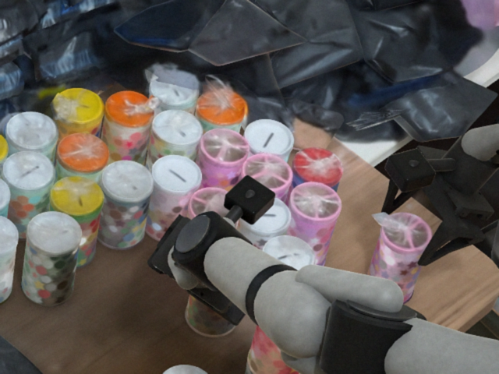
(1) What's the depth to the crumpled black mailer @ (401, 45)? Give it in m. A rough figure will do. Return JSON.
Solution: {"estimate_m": 2.4}
